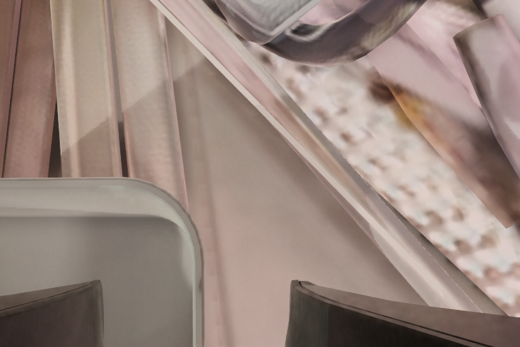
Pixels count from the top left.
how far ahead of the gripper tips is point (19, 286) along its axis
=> about 9.2 cm
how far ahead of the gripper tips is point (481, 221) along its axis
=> about 8.2 cm
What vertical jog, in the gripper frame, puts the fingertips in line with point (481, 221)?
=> down: 1.2 cm
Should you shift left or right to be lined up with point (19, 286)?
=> left
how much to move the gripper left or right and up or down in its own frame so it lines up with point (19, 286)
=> left: 5.6 cm, down: 3.7 cm
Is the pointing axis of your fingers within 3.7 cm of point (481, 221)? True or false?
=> false
